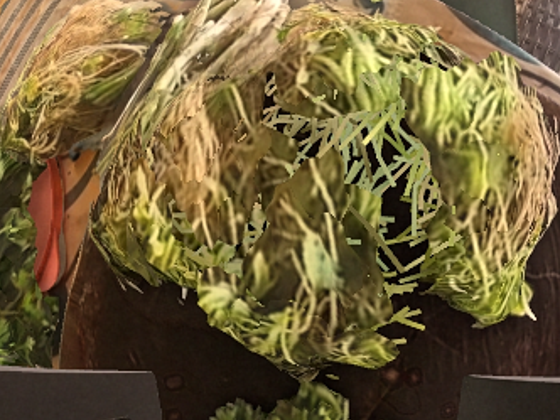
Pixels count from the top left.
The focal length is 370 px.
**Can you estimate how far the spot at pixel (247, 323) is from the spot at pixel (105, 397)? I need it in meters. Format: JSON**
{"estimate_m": 0.063}

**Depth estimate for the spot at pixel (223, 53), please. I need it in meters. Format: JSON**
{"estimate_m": 0.202}

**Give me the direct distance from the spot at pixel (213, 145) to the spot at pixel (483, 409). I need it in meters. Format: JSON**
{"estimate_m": 0.118}

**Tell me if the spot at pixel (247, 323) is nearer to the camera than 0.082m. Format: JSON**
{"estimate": false}

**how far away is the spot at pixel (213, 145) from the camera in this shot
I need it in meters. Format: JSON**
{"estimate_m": 0.135}

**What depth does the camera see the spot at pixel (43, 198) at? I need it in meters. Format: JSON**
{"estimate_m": 0.255}

